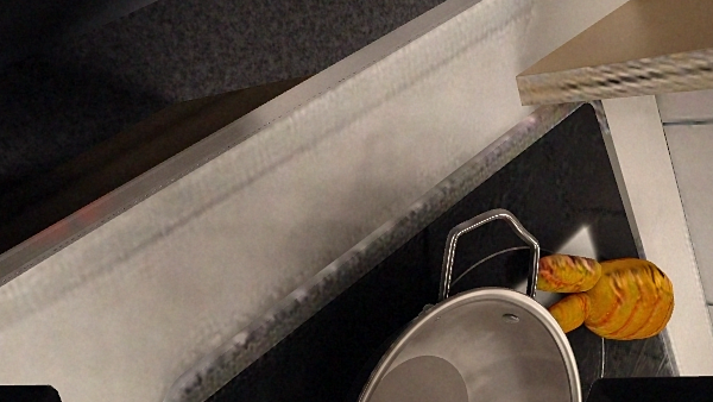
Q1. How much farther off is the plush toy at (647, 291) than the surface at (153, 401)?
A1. 7.6 cm.

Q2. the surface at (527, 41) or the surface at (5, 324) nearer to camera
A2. The surface at (5, 324).

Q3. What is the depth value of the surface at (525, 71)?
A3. 21.7 cm.

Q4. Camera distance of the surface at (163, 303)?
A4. 15.4 cm.

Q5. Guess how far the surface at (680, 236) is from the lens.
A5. 28.4 cm.

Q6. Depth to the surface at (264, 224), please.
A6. 16.8 cm.

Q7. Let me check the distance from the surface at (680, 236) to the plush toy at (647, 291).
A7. 6.9 cm.

